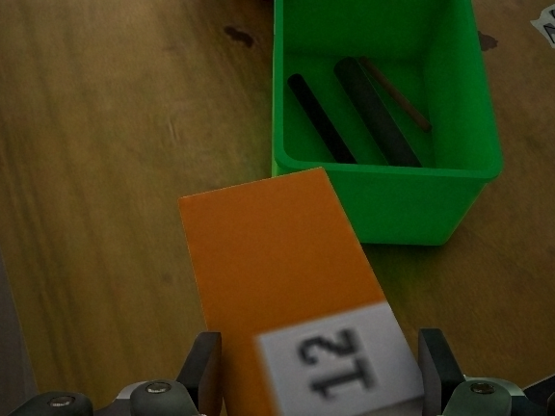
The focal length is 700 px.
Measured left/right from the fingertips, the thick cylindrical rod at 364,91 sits 1.0 inches to the right.
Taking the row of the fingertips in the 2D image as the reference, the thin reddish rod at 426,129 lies above it.
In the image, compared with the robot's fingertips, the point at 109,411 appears lower.
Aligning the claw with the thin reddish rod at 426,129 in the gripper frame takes 2.4 inches to the right and 1.9 inches up.
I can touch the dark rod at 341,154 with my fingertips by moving 0.5 inches to the right, 1.4 inches up and 7.8 inches forward.
